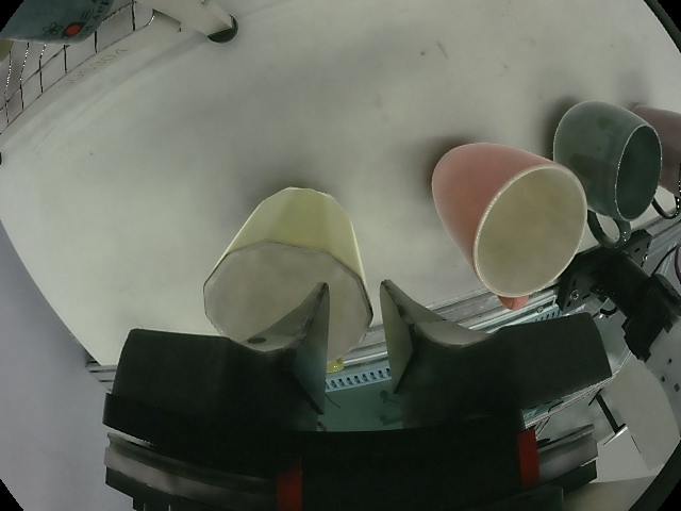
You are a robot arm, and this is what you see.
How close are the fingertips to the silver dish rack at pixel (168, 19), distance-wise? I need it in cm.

17.9 centimetres

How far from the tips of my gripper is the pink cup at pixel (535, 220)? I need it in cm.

14.1 centimetres

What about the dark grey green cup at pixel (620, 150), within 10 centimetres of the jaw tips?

no

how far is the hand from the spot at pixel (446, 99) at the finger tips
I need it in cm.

15.5 centimetres

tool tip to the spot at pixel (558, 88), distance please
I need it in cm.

24.9 centimetres

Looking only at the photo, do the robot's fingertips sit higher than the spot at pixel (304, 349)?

yes

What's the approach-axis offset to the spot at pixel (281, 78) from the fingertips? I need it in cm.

12.7 centimetres

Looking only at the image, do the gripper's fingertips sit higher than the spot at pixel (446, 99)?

no

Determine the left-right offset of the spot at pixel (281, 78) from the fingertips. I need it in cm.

4.8 centimetres left

